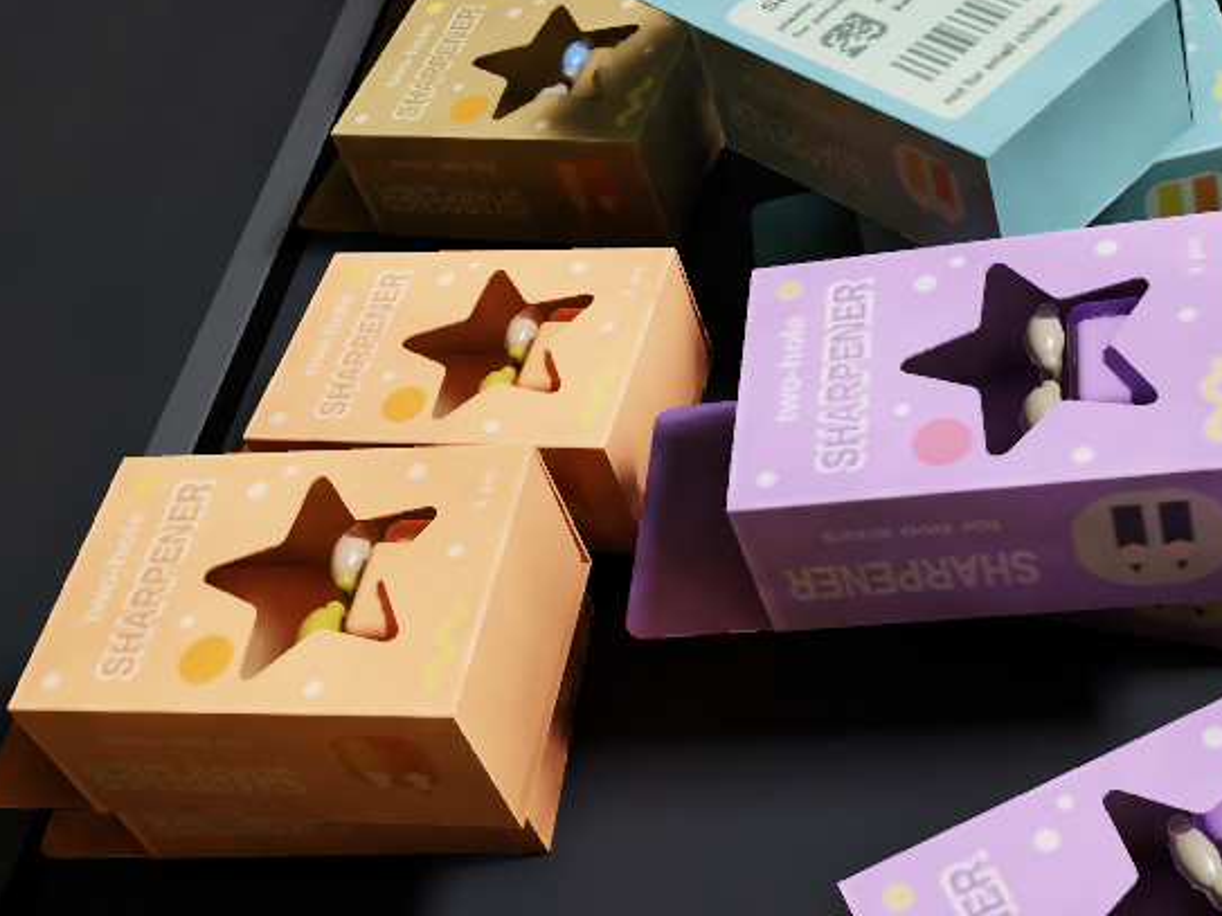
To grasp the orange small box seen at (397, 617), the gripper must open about 5.9 cm.
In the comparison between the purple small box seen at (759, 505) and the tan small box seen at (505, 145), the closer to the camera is the purple small box.
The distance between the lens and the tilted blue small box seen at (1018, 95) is 33.5 cm.
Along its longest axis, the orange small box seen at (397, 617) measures 8.3 cm.
